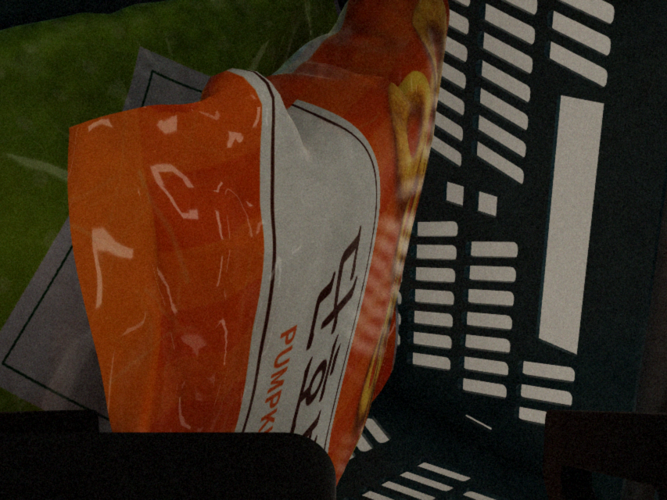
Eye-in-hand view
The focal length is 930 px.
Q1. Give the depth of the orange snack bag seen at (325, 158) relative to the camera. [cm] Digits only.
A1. 16.1

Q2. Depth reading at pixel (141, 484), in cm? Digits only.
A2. 9.9

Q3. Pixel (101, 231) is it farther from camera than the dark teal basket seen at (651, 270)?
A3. No.

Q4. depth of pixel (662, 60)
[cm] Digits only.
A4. 25.2

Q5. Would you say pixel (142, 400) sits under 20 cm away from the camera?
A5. Yes.

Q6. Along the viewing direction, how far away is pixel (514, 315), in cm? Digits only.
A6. 31.6

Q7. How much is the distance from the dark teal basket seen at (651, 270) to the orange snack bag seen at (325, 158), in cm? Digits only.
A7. 14.6

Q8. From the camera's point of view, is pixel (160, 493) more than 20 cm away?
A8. No.

